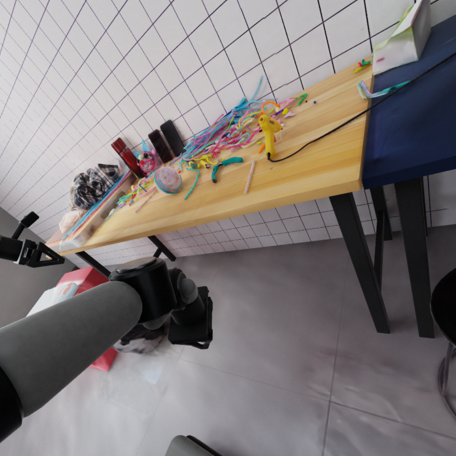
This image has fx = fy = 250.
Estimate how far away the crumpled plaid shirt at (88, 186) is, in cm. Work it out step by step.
Real span ~ 31.4 cm
Opposite edges: (73, 202), (111, 165)
Span in the image = sqrt((111 - 73)**2 + (202 - 165)**2) = 53 px
Distance = focal length * real span / span in the image = 250 * 31.4 / 53 = 148.1 cm
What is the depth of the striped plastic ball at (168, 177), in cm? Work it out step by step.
Real span ~ 9.9 cm
Opposite edges: (168, 166), (168, 194)
Span in the image = 194 - 166 = 28 px
Distance = focal length * real span / span in the image = 250 * 9.9 / 28 = 88.4 cm
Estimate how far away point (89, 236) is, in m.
1.28
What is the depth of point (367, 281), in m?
0.75
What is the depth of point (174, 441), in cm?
91.8
